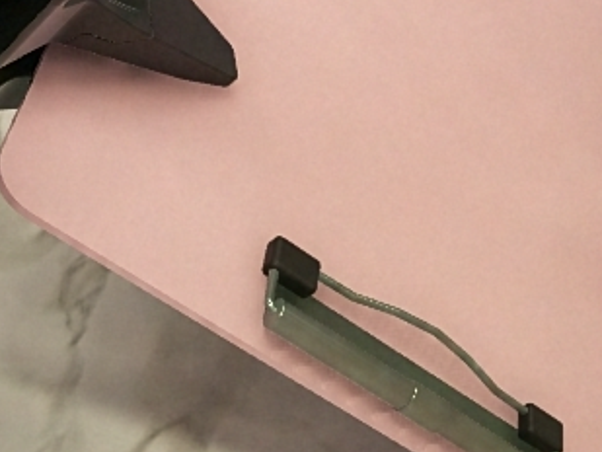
(1) What's the z-distance of the surface at 299,345 from the camera? Write numbers in words.
Solution: Two hundred seventy-five millimetres
(2) How far is it from the surface at 180,349 over to the surface at 373,141? Write numbers in words.
Solution: Eighty-five millimetres
(3) I'd like to know which is nearer the camera: the surface at 221,273 or the surface at 484,392.
Solution: The surface at 221,273
(4) Can you tell how far the surface at 143,425 is from the camera? Write numbers in words.
Solution: Three hundred forty-eight millimetres
(5) Please estimate how far the surface at 499,102 lies from the surface at 221,273. Write numbers in words.
Solution: One hundred fifty-two millimetres
